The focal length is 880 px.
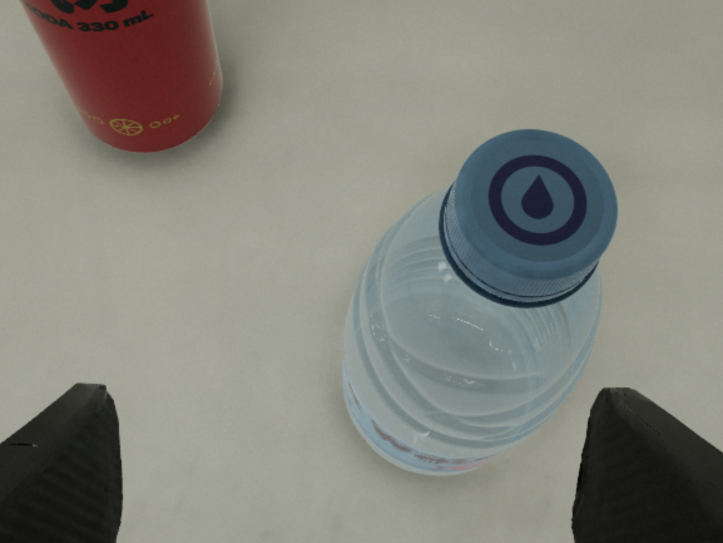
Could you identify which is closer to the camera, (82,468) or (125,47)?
(82,468)

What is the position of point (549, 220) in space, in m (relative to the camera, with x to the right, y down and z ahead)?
(0.034, -0.009, 0.161)

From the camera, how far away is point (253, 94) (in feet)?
1.156

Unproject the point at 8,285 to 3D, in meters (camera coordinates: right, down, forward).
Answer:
(-0.130, 0.005, 0.322)

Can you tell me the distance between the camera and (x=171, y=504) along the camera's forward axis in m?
0.299

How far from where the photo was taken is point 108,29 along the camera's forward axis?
25.7 cm

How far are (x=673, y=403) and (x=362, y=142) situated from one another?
151 millimetres

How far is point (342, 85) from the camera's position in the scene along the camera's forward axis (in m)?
0.355

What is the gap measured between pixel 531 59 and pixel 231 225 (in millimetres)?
142

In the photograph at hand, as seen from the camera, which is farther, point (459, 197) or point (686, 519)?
point (459, 197)

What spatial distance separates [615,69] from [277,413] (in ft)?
0.642

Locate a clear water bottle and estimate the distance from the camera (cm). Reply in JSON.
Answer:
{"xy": [425, 378], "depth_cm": 20.3}

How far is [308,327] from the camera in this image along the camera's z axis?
321mm

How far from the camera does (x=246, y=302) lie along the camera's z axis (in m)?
0.323

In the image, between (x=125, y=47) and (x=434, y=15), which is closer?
(x=125, y=47)

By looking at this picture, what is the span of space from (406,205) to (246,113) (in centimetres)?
7.4

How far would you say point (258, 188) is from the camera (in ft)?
1.111

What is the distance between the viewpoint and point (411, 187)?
1.121 feet
